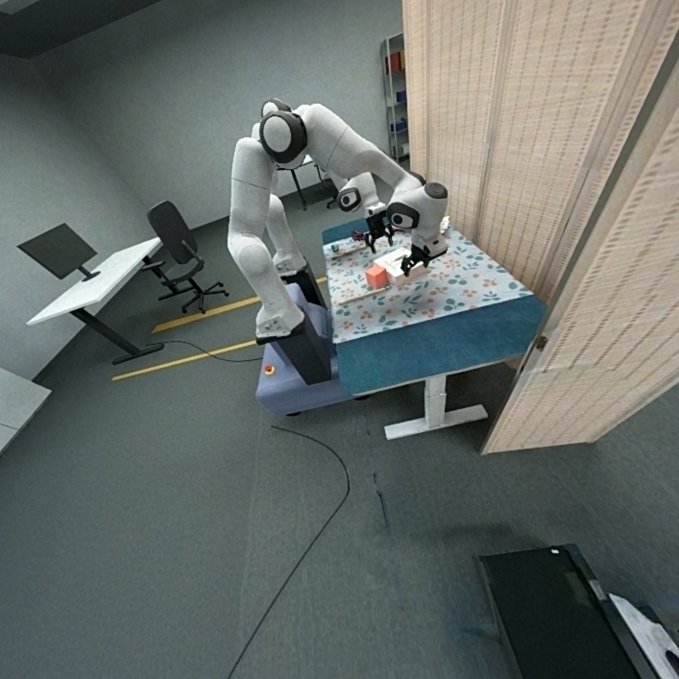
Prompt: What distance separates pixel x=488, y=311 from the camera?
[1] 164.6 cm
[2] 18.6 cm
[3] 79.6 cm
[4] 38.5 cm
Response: 3

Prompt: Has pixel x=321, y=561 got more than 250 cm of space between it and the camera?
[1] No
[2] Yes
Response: 1

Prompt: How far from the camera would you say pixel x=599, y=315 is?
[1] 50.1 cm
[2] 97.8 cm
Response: 1

